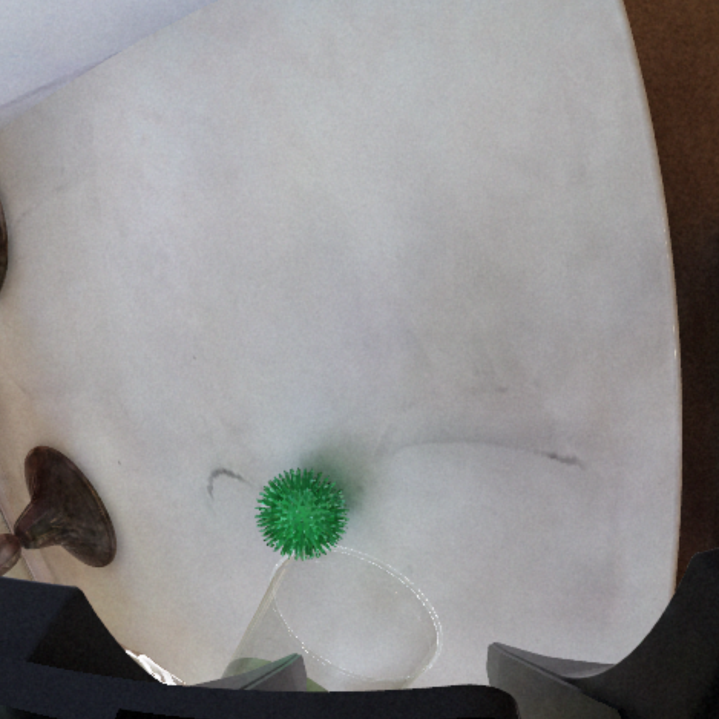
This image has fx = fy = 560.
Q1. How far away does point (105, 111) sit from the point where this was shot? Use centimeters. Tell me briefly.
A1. In camera coordinates, point (105, 111) has a depth of 23.0 cm.

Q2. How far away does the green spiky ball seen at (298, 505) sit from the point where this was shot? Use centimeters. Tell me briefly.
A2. In camera coordinates, the green spiky ball seen at (298, 505) has a depth of 22.0 cm.

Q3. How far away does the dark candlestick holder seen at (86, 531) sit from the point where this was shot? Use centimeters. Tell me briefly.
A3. In camera coordinates, the dark candlestick holder seen at (86, 531) has a depth of 32.5 cm.

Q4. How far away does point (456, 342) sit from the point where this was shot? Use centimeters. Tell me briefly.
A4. In camera coordinates, point (456, 342) has a depth of 19.8 cm.

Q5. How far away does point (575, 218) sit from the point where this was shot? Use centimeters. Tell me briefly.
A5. In camera coordinates, point (575, 218) has a depth of 16.8 cm.

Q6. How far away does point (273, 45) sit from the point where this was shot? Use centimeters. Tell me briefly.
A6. In camera coordinates, point (273, 45) has a depth of 18.9 cm.

